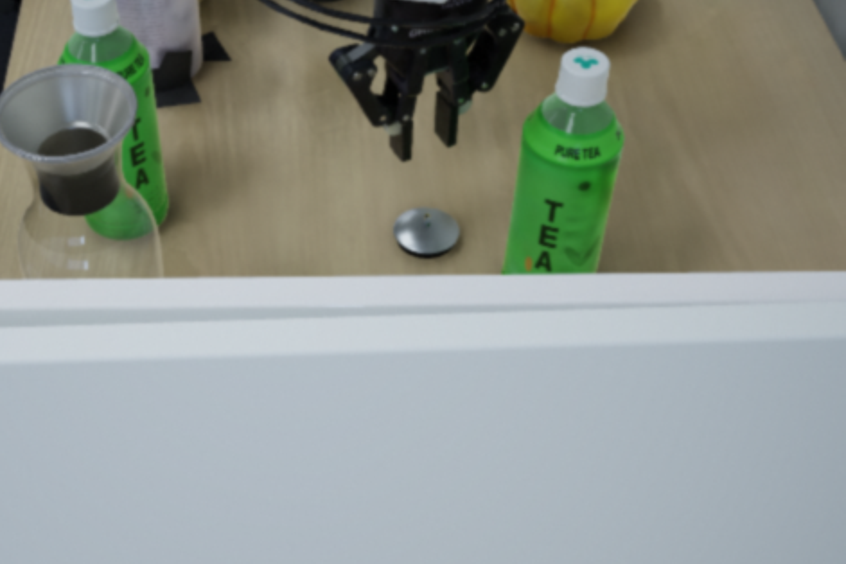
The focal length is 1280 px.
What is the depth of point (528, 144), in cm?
83.8
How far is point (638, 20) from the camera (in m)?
1.179
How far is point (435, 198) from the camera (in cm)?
102.4
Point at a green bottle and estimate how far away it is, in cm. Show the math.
Pixel: (559, 223)
Edges: (515, 181), (612, 195)
Apparent span = sqrt((612 - 515)^2 + (195 - 181)^2) = 98 px
True span: about 6.4 cm
Distance from the camera = focal length * true span / apparent span = 1280 * 6.4 / 98 = 83.6 cm
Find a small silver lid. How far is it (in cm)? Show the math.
Pixel: (419, 237)
Edges: (393, 232), (459, 232)
Apparent span = 459 - 393 = 66 px
True span: about 5.1 cm
Distance from the camera = focal length * true span / apparent span = 1280 * 5.1 / 66 = 98.9 cm
